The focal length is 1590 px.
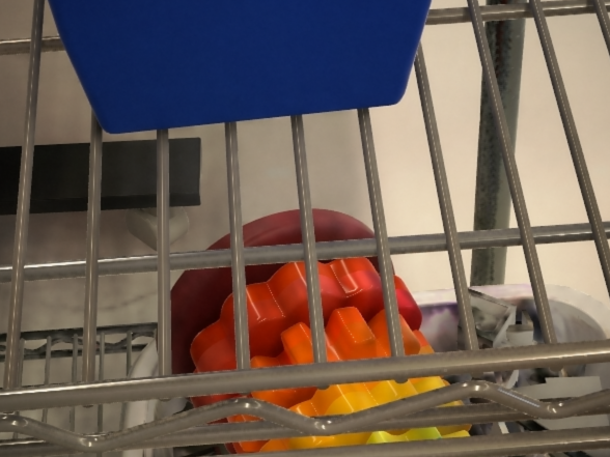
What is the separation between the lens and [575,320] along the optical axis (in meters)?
1.011

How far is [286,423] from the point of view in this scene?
41.2 cm

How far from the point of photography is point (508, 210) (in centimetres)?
109.7

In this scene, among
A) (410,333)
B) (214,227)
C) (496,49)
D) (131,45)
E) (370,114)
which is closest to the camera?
(131,45)

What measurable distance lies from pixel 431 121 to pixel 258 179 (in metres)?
1.017

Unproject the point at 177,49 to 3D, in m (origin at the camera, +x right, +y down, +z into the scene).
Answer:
(-0.035, -0.050, 0.443)

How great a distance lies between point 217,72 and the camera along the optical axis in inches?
17.78

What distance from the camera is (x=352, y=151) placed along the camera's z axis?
1.505 metres

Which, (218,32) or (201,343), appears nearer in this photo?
(218,32)

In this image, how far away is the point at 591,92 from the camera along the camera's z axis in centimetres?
155.3

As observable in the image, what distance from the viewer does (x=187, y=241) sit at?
1.430 metres

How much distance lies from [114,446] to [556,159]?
3.672 ft

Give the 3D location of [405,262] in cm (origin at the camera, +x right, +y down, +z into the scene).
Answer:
(8.9, 3.0, 140.4)

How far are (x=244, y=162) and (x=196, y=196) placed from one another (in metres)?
0.143

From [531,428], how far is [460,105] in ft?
2.145

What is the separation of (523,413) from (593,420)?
524 millimetres

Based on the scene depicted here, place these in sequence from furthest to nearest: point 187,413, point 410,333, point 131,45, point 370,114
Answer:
1. point 370,114
2. point 410,333
3. point 131,45
4. point 187,413

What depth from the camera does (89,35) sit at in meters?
0.435

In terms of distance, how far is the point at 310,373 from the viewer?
15.78 inches

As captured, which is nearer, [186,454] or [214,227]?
[186,454]

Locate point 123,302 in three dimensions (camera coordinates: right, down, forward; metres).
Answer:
(-0.158, 0.064, 1.382)

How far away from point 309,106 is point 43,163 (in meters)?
0.959

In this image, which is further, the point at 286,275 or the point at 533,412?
the point at 286,275
